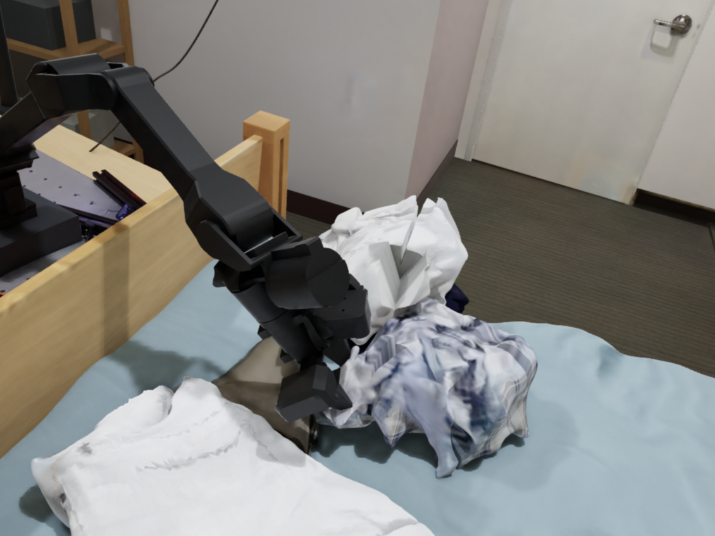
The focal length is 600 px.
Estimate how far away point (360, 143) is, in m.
2.446
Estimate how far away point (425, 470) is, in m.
0.733
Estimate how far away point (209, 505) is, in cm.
59.0
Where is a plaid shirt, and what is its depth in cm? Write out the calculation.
Pixel: (421, 356)
Endpoints: (352, 347), (528, 430)
Span in pixels = √((528 - 352)² + (430 - 347)²) = 195 px
Real span ≈ 25.3 cm
Distance = focal length · real span / span in pixels = 600 · 25.3 / 195 = 77.8 cm
